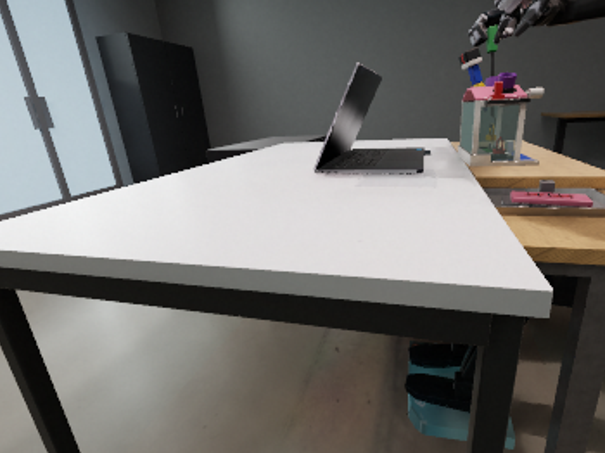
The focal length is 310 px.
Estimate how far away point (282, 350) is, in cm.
122.1
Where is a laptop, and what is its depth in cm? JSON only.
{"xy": [329, 161], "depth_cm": 83.1}
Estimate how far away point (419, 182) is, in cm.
61.8
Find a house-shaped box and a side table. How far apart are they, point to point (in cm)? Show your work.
House-shaped box: pixel (483, 113), depth: about 69.9 cm
Side table: pixel (566, 246), depth: about 38.9 cm
Gap in the image plane: about 26.2 cm
Depth gap = 69.9 - 38.9 = 31.0 cm
Distance = sqrt(gap in the image plane^2 + depth gap^2) = sqrt(26.2^2 + 31.0^2) = 40.6 cm
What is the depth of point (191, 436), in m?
0.910
